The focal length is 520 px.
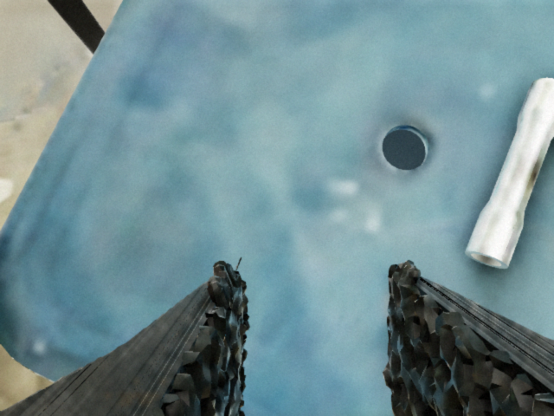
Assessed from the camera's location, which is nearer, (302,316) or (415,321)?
(415,321)

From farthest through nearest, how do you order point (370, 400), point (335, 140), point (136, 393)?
point (335, 140) → point (370, 400) → point (136, 393)

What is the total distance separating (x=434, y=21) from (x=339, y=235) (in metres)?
0.099

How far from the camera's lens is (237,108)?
0.211 m

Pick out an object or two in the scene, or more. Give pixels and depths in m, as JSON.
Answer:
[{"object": "metal tube socket", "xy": [531, 139], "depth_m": 0.186}]

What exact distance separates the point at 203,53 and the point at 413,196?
0.104m

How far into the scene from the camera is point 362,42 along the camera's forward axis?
21.5 cm

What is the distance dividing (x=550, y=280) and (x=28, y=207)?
0.661 feet

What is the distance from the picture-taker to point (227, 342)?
2.48 inches

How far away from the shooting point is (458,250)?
0.640 ft

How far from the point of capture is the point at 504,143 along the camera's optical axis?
203mm

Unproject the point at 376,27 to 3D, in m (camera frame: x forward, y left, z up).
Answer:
(0.216, -0.042, 0.076)

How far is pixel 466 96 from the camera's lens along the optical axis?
20.8cm

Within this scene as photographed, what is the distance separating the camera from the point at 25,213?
0.203m

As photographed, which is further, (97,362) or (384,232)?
(384,232)

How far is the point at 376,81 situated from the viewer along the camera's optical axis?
0.693 ft

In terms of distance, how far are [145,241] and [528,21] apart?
180 millimetres

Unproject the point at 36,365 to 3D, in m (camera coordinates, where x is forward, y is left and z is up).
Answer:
(0.192, 0.089, -0.058)
